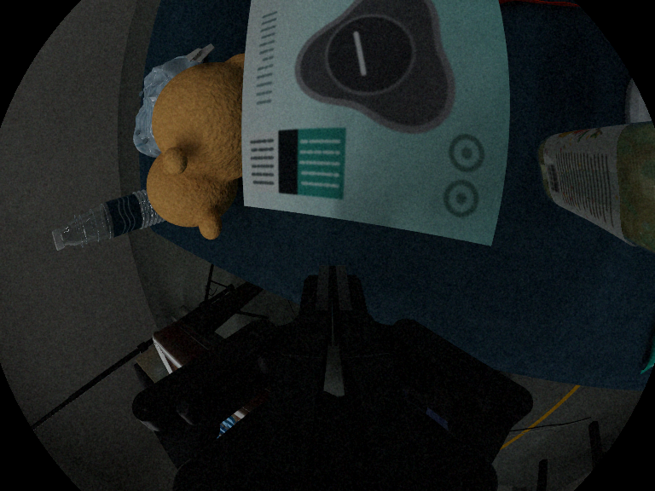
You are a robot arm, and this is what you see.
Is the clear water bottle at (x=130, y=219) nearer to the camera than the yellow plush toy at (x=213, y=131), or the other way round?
the yellow plush toy
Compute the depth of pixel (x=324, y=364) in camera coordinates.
roughly 0.088 m
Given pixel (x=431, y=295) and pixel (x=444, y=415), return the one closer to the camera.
pixel (x=444, y=415)
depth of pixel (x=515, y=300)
roughly 0.187 m
